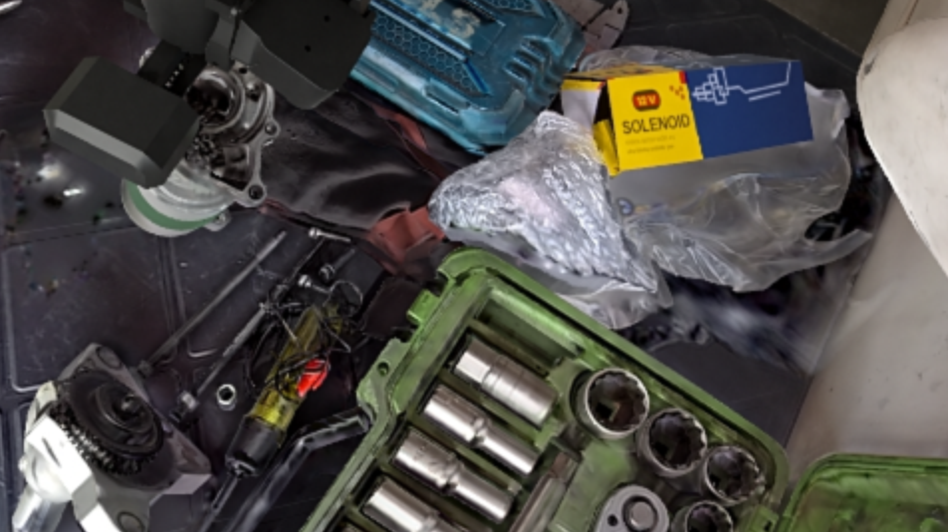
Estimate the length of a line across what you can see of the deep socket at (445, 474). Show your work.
Actual span ≈ 7.4 cm
Endpoints: (400, 446), (507, 512)
Span in the image = sqrt((507 - 400)^2 + (512 - 446)^2) = 126 px
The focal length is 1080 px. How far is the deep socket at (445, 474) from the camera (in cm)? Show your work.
Distance from the camera = focal length * actual span / span in the image = 1080 * 7.4 / 126 = 63.4 cm
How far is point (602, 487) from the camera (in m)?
0.659
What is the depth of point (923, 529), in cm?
59.3
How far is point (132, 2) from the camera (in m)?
0.525
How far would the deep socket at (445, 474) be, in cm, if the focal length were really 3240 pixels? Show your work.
Distance from the camera = focal length * actual span / span in the image = 3240 * 7.4 / 126 = 190.3 cm
